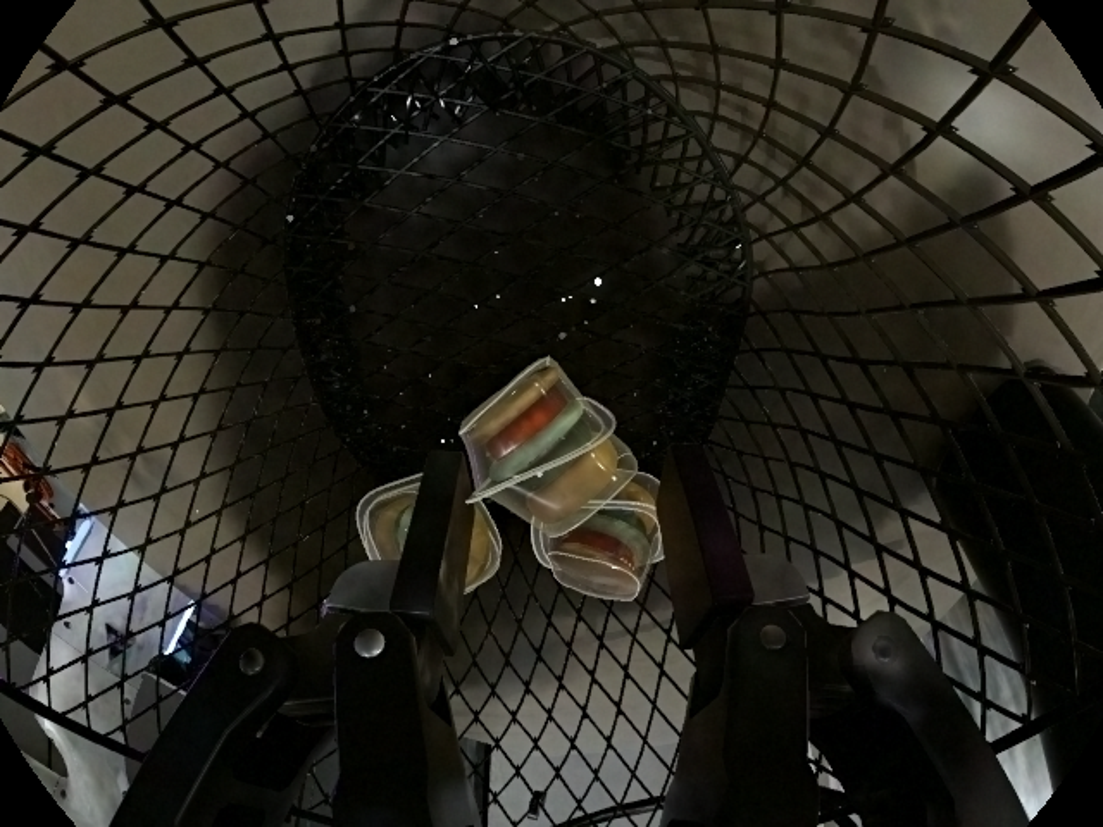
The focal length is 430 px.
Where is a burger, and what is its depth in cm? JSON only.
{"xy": [554, 440], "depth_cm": 8.3}
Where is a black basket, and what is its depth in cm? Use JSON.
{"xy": [631, 73], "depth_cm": 6.2}
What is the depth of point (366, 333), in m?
0.101
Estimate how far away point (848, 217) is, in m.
0.080
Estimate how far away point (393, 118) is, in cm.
6.6
